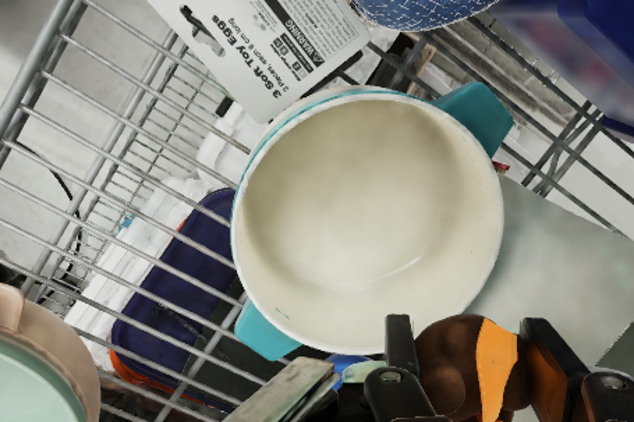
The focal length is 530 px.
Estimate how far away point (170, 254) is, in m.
0.668
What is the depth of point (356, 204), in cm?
29.1
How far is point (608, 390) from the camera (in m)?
0.114
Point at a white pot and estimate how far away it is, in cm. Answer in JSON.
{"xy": [321, 255], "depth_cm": 29.9}
